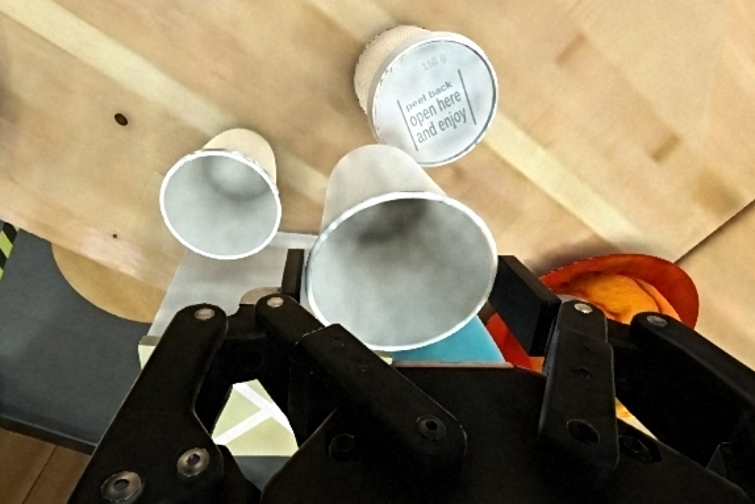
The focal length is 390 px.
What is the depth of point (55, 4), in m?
0.28
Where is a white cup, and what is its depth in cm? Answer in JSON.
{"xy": [376, 242], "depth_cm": 23.5}
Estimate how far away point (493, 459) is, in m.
0.07
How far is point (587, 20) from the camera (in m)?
0.30
